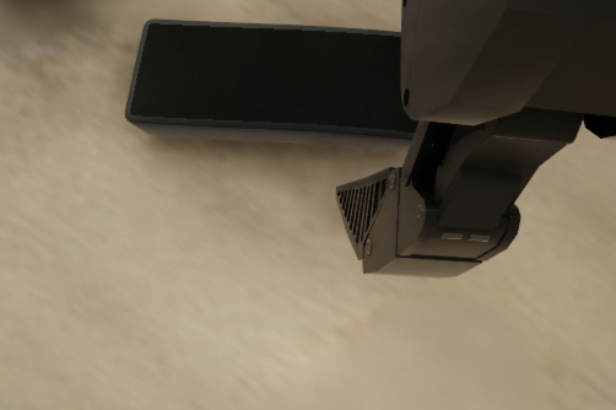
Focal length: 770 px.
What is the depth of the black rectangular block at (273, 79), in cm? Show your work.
Physical size ≈ 4.8 cm
Edges: (270, 142), (277, 24)
Size in pixels = √((277 - 270)² + (142 - 24)²) = 118 px
Depth = focal length · physical size / size in pixels = 770 · 4.8 / 118 = 31.3 cm
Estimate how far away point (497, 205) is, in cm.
17.9
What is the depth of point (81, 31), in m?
0.337
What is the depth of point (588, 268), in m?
0.306
